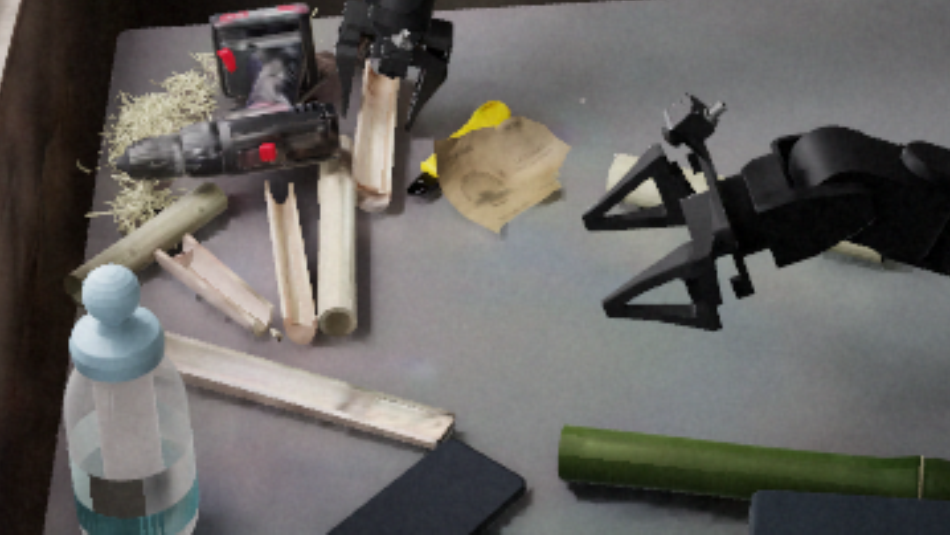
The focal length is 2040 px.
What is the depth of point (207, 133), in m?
1.760
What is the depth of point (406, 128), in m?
1.885
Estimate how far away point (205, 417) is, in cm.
155.1
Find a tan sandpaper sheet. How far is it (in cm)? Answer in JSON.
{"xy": [504, 173], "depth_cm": 181.9}
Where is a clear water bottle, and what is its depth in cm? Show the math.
Location: (107, 451)
Endpoints: (69, 458), (193, 442)
Size in the image = √((193 − 69)² + (458 − 442)²) = 125 px
Real size ≈ 8.5 cm
Depth = focal length × real size / size in the image = 2040 × 8.5 / 125 = 138.7 cm
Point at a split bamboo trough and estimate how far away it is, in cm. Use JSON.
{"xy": [371, 128], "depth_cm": 189.5}
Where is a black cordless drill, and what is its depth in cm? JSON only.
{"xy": [250, 136], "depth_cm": 175.7}
